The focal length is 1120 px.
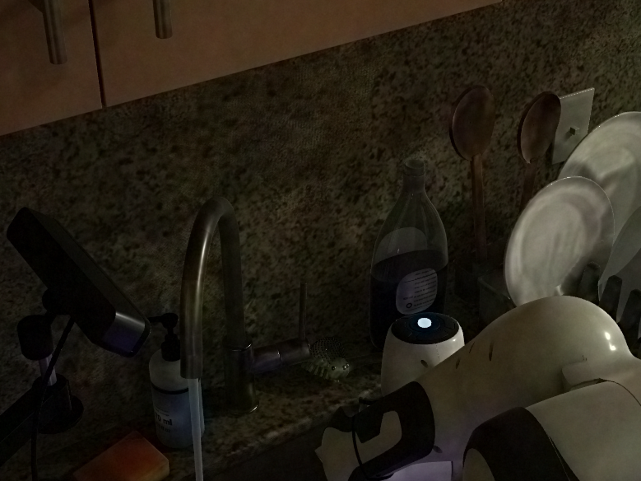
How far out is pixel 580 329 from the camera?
764mm

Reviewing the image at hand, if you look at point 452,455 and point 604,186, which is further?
point 604,186

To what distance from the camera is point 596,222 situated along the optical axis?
150.5cm

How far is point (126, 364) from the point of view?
4.509 feet

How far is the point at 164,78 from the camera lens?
2.827 ft

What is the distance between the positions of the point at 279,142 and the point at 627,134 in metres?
0.509

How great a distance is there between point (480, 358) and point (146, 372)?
67.6 centimetres

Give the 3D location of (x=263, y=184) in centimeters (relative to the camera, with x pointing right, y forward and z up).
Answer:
(-6.9, 136.3, 6.9)

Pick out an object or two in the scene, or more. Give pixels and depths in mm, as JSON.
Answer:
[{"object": "orange sponge", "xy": [126, 459], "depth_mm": 1325}, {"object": "faucet spout", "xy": [243, 382], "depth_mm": 1401}, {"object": "animal-shaped scrubber", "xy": [332, 353], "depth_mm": 1450}, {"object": "soap bottle", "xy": [411, 249], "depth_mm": 1437}, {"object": "wooden spoon", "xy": [473, 133], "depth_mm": 1432}]

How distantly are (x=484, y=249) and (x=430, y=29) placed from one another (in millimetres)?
326

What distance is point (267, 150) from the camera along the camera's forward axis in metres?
1.341

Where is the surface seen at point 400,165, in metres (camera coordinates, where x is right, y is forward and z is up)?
(0.106, 1.479, 0.100)

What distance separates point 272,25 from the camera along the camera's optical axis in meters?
0.895

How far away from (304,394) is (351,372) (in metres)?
0.078

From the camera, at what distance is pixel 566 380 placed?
29.44 inches

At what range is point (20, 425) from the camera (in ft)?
2.641

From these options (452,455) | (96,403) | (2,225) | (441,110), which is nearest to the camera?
(452,455)

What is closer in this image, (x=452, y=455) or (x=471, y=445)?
(x=471, y=445)
